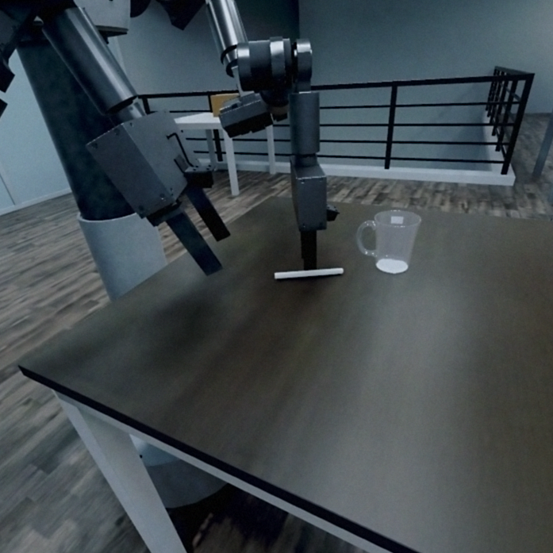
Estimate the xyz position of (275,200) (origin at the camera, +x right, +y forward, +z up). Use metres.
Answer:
(-0.002, 1.085, 0.246)

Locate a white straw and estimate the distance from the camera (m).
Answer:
(323,272), 0.657 m

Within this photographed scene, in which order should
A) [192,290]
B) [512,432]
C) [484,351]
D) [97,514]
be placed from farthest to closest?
[97,514]
[192,290]
[484,351]
[512,432]

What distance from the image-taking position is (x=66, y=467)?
1183 millimetres

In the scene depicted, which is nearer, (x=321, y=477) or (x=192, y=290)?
(x=321, y=477)

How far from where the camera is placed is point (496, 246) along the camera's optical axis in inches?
28.18

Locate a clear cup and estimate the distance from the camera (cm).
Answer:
(398, 241), 60.7 cm

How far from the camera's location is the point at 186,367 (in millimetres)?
476

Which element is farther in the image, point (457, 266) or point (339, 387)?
point (457, 266)

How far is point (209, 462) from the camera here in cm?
37.2

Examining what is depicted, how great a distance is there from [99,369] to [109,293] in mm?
385

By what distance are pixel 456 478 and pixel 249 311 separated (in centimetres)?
36.6

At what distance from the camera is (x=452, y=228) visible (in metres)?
0.807

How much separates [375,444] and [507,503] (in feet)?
0.397

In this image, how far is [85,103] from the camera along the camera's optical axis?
2.044ft

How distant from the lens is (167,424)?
0.398m

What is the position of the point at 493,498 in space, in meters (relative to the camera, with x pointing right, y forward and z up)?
(0.200, 0.303, -0.204)

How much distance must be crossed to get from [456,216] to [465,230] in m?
0.088

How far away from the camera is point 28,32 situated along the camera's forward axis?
21.56 inches
